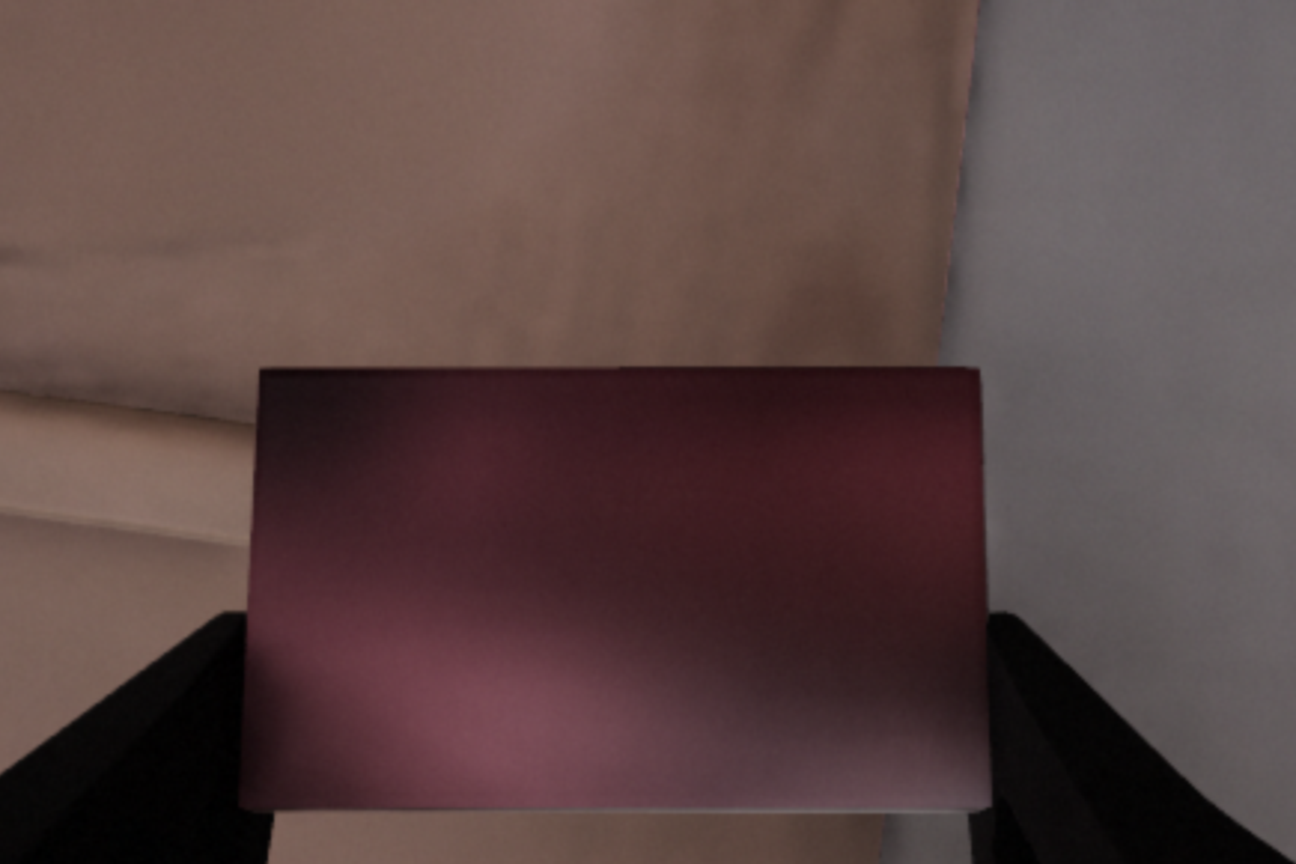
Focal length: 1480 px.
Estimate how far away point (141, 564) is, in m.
0.253
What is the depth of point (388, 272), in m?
0.260
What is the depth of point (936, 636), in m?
0.114
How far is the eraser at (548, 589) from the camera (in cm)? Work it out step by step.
Real size ≈ 5.8 cm
Edge pixels: (248, 589), (989, 589)
Size in pixels = 989 - 248 = 741 px
Depth = focal length · real size / size in pixels = 1480 · 5.8 / 741 = 11.6 cm
